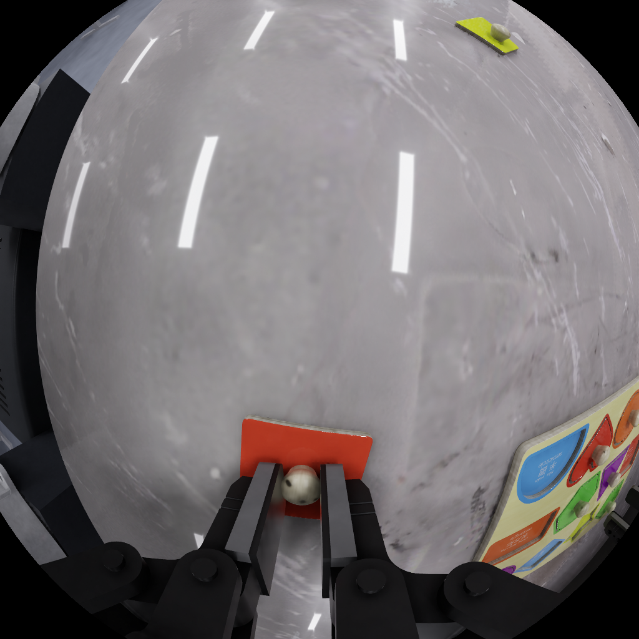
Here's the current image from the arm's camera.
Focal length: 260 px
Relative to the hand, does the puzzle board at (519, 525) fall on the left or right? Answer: right
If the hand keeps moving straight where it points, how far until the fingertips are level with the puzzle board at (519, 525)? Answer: The puzzle board at (519, 525): 0.9 cm.
